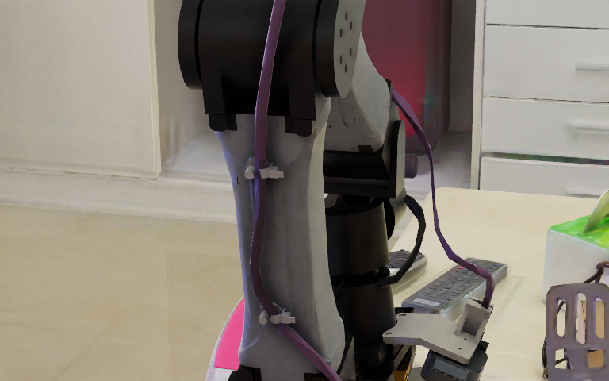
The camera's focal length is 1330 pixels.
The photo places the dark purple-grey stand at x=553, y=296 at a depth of 1.09m.
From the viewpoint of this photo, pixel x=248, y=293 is 0.83m away.
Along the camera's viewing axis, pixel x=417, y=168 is 3.00m out.
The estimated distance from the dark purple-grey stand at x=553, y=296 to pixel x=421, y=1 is 1.84m.
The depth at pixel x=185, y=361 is 2.28m.
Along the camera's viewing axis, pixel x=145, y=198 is 3.00m out.
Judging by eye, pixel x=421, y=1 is 2.86m from the camera.
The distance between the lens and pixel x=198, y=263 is 2.73m.
